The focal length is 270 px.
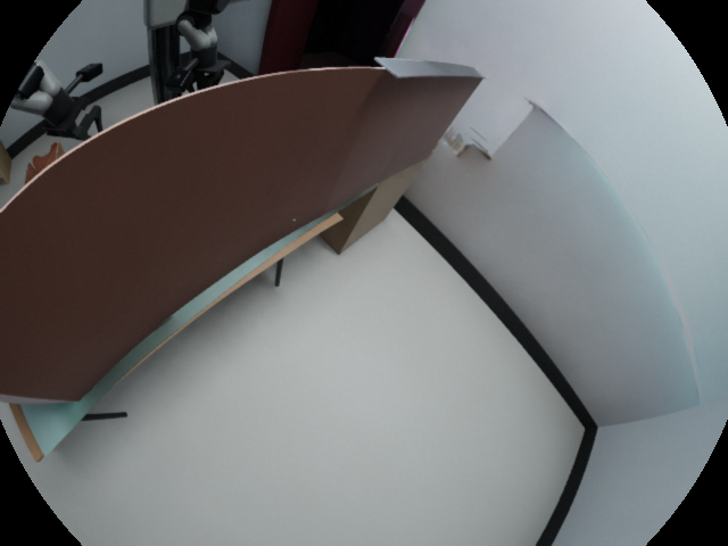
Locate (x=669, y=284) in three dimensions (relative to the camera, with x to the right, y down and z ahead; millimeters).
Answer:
(1375, 54, 647)

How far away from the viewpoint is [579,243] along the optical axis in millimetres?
936

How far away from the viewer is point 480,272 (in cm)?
143.3

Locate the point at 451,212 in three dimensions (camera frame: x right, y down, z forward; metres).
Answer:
(0.455, -0.318, 1.339)

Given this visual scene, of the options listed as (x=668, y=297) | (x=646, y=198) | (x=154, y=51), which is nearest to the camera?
(x=154, y=51)

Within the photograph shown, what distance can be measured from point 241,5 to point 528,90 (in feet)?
6.784

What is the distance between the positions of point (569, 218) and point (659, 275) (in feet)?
1.785

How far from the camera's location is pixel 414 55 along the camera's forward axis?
0.914m

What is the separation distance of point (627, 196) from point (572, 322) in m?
0.759

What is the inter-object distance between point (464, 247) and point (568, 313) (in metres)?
0.700

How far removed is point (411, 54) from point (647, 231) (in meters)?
1.277

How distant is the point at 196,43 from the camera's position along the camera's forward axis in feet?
0.978

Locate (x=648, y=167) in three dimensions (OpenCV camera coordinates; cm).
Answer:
(106.1, -39.2, 54.2)

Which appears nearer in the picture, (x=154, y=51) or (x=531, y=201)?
(x=154, y=51)

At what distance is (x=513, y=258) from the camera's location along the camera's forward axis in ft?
4.053

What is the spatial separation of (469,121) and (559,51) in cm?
51.3

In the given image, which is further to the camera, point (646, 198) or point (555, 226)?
point (555, 226)

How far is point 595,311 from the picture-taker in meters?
1.020

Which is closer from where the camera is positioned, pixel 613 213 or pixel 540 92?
pixel 540 92

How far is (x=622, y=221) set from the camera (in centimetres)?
73.2

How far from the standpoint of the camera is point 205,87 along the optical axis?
1.265 feet

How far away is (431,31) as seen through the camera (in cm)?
79.0

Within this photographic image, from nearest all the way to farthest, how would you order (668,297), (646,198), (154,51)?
(154,51)
(646,198)
(668,297)
